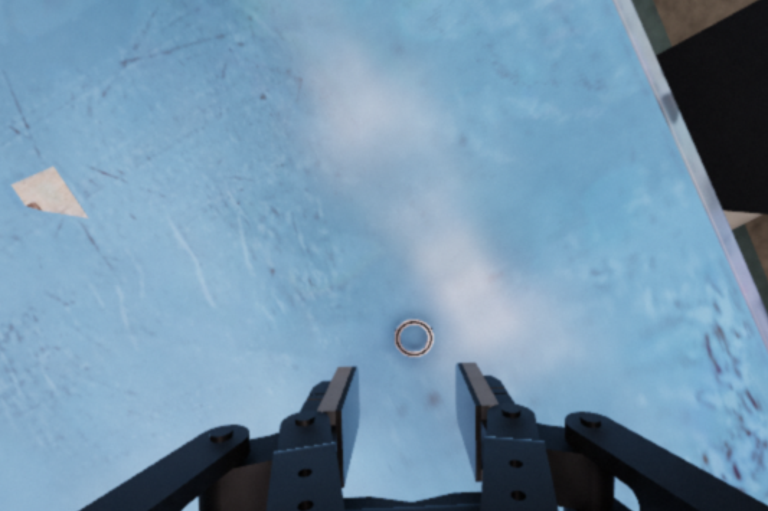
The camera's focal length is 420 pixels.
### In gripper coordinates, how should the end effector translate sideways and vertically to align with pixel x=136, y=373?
It's 5.8 inches left and 0.9 inches down in the gripper's frame.

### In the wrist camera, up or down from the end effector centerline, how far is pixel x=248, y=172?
3.3 inches up.

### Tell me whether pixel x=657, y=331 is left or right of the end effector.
It's right for pixel x=657, y=331.

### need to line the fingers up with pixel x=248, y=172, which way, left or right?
Left!

